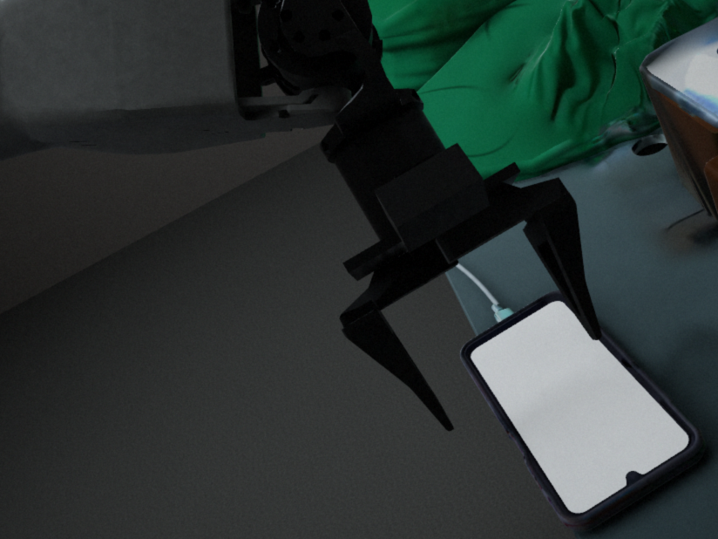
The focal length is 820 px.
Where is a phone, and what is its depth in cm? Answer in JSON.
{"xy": [611, 421], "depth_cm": 41.7}
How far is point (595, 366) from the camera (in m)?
0.453
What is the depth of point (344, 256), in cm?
229.8
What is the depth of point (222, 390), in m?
2.018
